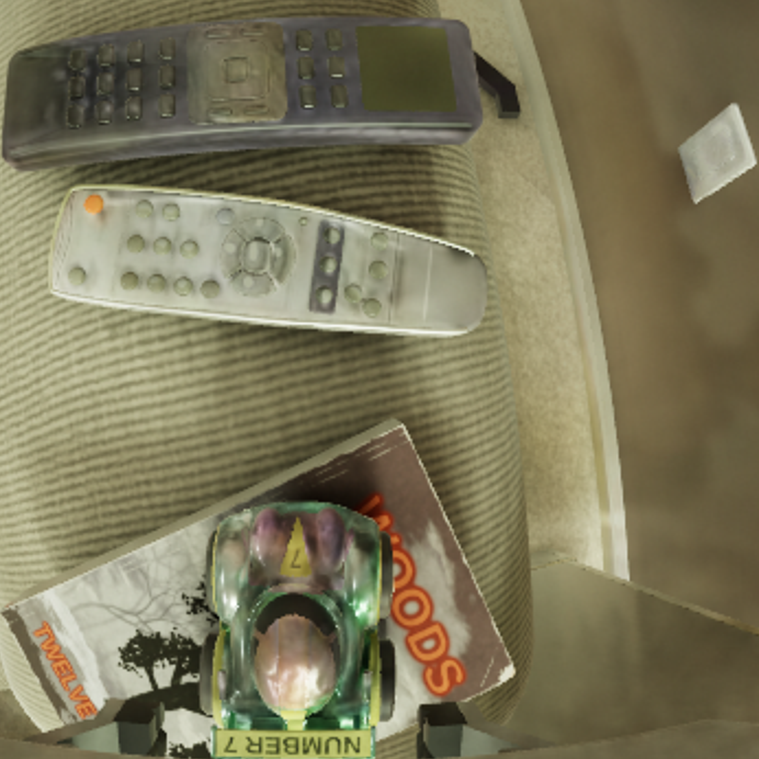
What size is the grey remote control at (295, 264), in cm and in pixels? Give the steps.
True size: about 16.7 cm
Opposite edges: (52, 238), (489, 285)
Size in pixels = sqrt((489 - 52)^2 + (285 - 238)^2) = 440 px
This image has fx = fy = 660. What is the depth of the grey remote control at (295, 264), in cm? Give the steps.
Distance = focal length * true size / size in pixels = 660 * 16.7 / 440 = 25.1 cm
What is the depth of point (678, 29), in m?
0.582
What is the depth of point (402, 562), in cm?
22.7
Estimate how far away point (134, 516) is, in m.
0.262
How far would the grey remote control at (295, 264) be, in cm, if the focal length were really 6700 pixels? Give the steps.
Distance = focal length * true size / size in pixels = 6700 * 16.7 / 440 = 254.3 cm
